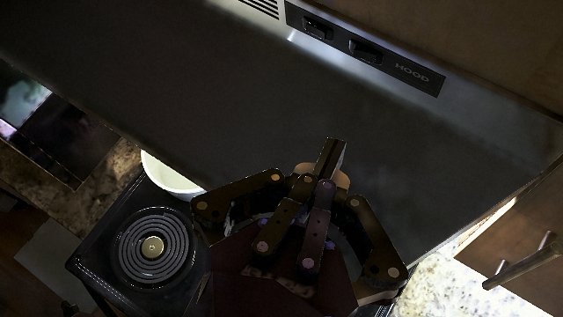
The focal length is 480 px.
Judging by eye, the range hood light switch at (369,56) is 385 mm from the camera.
The direct distance between the hood fan switch at (313,30) and the range hood light switch at (369,56) works out to 52 mm.
From the viewpoint of this photo, the hood fan switch at (313,30) is 398 mm away.
Of the spot at (302,191) and the spot at (77,294), the lower depth value goes to the spot at (302,191).
